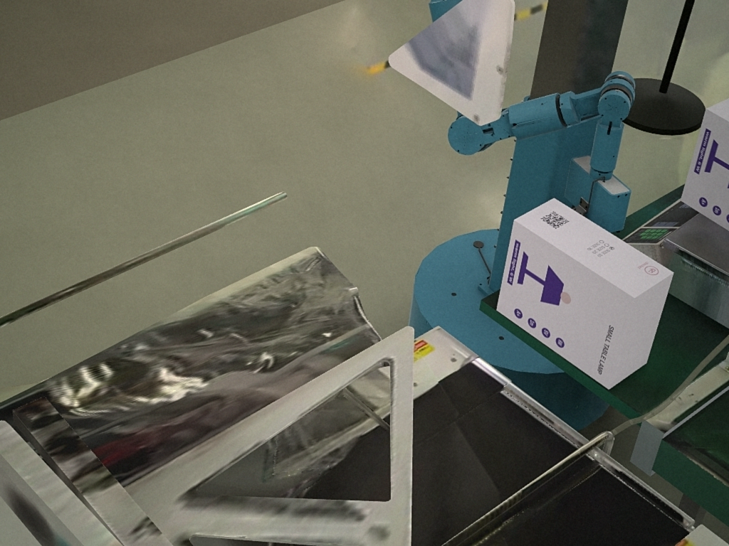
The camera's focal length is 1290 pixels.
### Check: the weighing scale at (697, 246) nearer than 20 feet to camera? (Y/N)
Y

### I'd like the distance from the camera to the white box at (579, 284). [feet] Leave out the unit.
7.4

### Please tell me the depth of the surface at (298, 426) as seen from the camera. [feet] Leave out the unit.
6.9

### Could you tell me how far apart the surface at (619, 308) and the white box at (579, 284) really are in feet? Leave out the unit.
0.3

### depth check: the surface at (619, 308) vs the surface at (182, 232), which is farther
surface at (182, 232)

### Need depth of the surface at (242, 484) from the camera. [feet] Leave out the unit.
6.5

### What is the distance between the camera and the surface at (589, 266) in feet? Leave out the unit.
7.3

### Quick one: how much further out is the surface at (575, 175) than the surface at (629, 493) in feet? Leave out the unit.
1.3

